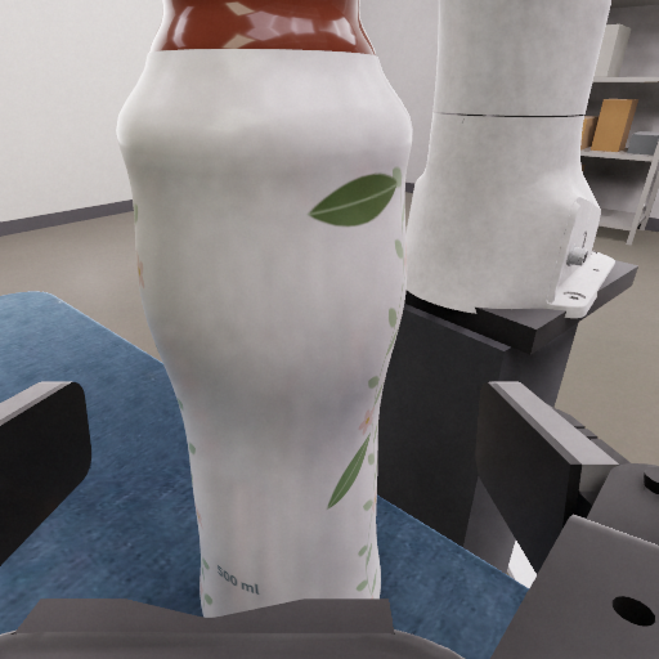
How far into the scene is the white bottle located at column 232, row 202, counting from the camera?
[A] 2.7 centimeters [B] 7.5 centimeters [C] 4.5 centimeters [D] 1.6 centimeters
Answer: [B]
Between the spot at pixel column 256, row 139 and the spot at pixel column 299, row 445, which is nearer the lens?
[A] the spot at pixel column 299, row 445 [B] the spot at pixel column 256, row 139
Answer: [B]
distance camera the spot at pixel column 265, row 470
[A] 10.5 centimeters [B] 27.7 centimeters [C] 17.1 centimeters
Answer: [A]
Tell me: the spot at pixel column 85, row 604 or the spot at pixel column 201, row 324, which is nearer the camera?
[A] the spot at pixel column 201, row 324 [B] the spot at pixel column 85, row 604
Answer: [B]
camera to the spot at pixel column 41, row 416 distance pls
[A] 8.5 centimeters [B] 5.0 centimeters
Answer: [A]
